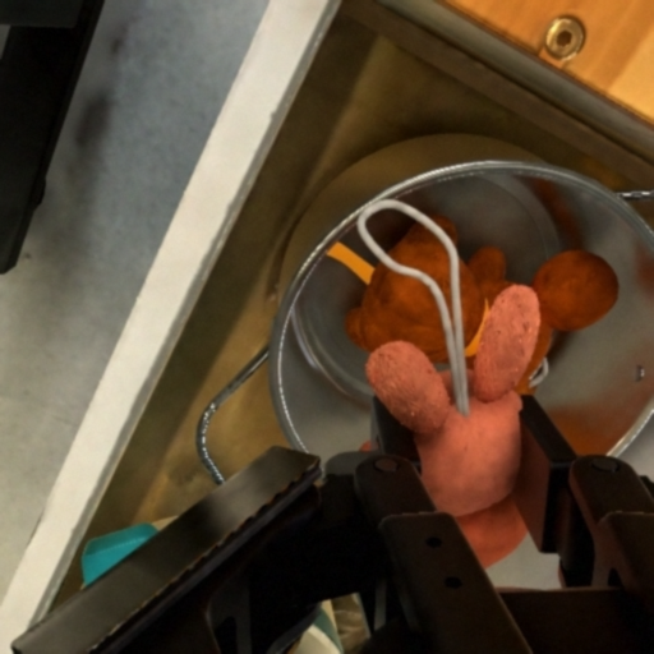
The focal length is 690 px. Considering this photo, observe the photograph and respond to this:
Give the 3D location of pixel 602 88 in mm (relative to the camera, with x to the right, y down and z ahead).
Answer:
(60, -52, 149)

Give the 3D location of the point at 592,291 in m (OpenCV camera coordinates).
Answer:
(0.084, -0.011, 0.218)

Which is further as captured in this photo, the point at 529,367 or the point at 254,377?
the point at 254,377

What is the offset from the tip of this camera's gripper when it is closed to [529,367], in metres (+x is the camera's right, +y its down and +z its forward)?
(0.038, -0.012, 0.060)

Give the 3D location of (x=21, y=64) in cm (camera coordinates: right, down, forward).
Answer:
(-26.3, -22.6, 59.1)

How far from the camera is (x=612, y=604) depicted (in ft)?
0.318

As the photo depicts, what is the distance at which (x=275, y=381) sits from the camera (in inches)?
7.96

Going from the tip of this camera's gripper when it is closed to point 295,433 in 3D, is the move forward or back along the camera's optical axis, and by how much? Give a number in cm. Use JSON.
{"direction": "forward", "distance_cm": 3.6}

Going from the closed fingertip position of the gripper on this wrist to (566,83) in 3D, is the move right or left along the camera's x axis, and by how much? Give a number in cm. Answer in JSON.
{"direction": "right", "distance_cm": 2.8}

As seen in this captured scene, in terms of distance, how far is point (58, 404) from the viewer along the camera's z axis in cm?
84.5

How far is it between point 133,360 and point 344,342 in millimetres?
97

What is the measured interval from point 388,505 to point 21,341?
2.593 ft

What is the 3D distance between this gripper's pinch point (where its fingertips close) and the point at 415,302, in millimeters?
52

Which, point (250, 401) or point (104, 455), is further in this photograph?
point (250, 401)

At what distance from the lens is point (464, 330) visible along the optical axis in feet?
0.743

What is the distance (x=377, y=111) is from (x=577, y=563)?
0.158m

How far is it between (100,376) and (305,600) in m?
0.757

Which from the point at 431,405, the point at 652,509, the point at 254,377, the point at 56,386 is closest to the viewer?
the point at 652,509

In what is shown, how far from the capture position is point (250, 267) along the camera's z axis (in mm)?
256

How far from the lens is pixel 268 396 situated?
27.9cm

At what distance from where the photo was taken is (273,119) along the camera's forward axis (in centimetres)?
16.6

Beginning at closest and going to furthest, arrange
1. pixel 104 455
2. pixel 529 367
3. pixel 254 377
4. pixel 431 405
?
pixel 431 405, pixel 104 455, pixel 529 367, pixel 254 377

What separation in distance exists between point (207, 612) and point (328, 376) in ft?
0.583

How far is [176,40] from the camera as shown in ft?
2.239

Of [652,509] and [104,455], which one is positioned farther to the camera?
[104,455]

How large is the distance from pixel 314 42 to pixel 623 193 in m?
0.096

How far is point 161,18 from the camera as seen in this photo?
675mm
